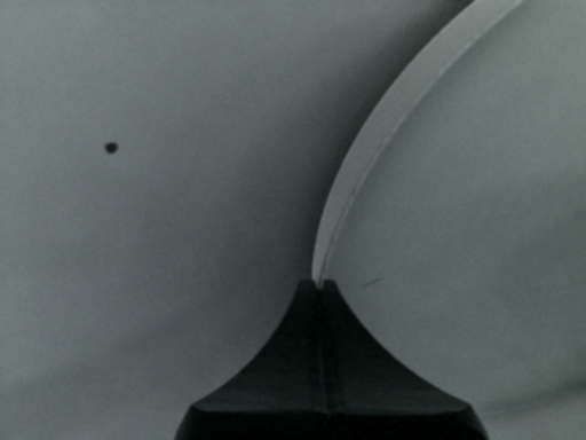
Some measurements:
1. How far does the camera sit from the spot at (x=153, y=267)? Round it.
18cm
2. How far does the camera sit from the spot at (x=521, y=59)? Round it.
16cm
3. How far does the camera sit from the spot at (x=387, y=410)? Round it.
10cm
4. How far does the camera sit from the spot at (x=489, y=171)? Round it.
18cm
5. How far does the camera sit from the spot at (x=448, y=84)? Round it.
16cm
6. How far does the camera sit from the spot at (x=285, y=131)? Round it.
17cm
